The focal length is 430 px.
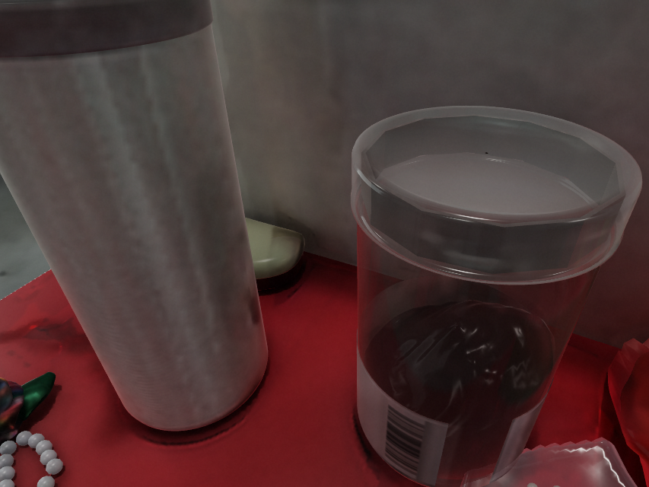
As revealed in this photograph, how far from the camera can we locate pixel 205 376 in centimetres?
20.3

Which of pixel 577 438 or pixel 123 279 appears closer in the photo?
pixel 123 279

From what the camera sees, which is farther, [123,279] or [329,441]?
[329,441]

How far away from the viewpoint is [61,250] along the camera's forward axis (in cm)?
15.7

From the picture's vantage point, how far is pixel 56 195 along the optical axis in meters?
0.141

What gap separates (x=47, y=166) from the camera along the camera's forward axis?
0.443ft

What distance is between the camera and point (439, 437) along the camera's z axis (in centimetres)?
16.4

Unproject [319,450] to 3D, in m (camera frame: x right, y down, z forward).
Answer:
(-0.002, 0.103, 0.212)

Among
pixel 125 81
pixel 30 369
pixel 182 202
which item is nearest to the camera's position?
pixel 125 81

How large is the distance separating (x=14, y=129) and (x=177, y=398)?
0.434 ft

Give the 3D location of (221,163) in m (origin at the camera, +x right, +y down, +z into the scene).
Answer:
(-0.039, -0.031, 0.167)

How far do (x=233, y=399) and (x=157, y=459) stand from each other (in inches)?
1.75

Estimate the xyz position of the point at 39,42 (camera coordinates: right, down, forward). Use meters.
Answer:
(-0.074, -0.052, 0.114)

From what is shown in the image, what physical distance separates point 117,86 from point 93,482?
18.4 cm

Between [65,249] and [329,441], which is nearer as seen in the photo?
[65,249]

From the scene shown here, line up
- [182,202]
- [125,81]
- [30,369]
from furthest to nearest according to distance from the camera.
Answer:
[30,369]
[182,202]
[125,81]

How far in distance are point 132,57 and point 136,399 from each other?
0.156 m

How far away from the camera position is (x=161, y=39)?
12.8 centimetres

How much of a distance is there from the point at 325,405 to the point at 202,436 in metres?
0.065

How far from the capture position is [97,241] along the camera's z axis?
0.151 m

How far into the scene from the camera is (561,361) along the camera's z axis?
24.7 cm

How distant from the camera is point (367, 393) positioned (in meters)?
0.187
